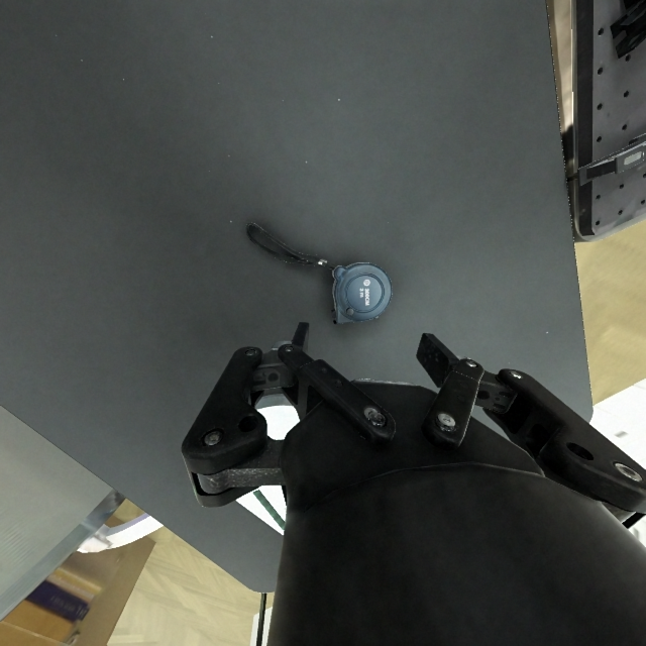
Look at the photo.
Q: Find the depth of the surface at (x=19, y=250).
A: 19.2 cm.
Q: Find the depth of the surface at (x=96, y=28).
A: 15.8 cm.
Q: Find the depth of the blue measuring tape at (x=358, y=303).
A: 21.0 cm.
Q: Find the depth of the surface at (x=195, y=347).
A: 23.7 cm.
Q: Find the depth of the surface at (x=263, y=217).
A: 20.8 cm.
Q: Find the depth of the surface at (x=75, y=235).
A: 19.4 cm.
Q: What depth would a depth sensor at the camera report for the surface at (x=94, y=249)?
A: 19.9 cm.
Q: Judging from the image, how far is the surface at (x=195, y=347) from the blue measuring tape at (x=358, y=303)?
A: 19.3 cm.
